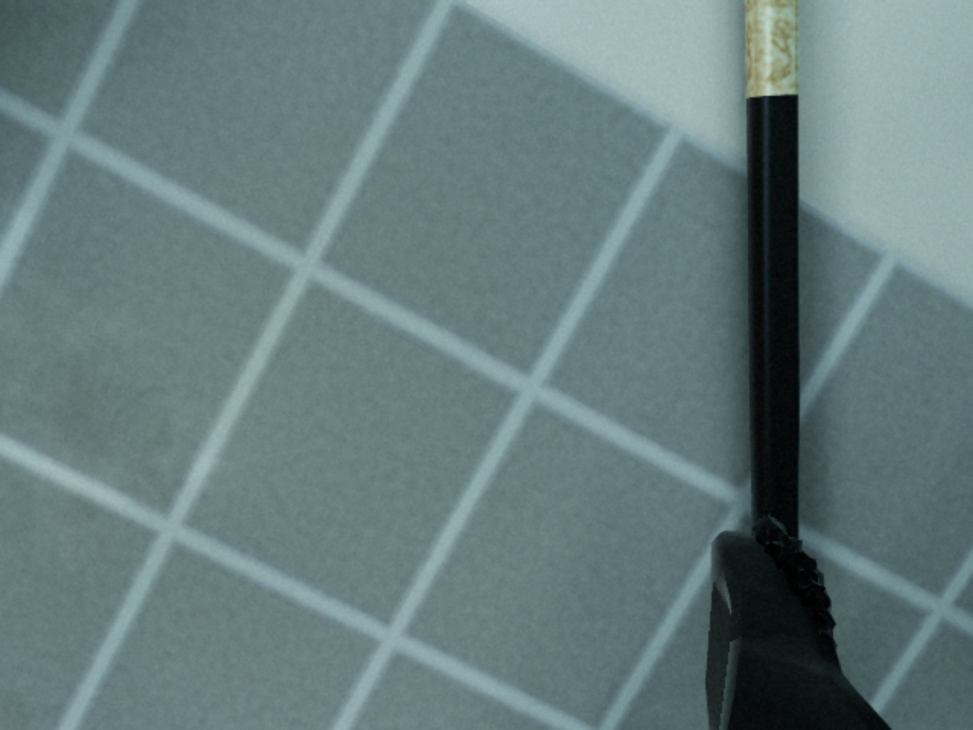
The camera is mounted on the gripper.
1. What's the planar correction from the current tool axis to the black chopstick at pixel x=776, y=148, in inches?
0.1 inches to the left / 1.7 inches up
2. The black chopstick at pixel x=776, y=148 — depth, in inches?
6.0 inches
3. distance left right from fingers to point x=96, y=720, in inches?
4.4 inches to the left
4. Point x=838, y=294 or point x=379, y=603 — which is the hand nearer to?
Point x=838, y=294
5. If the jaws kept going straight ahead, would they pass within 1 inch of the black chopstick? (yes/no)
No
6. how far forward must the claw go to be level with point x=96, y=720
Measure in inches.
1.5 inches
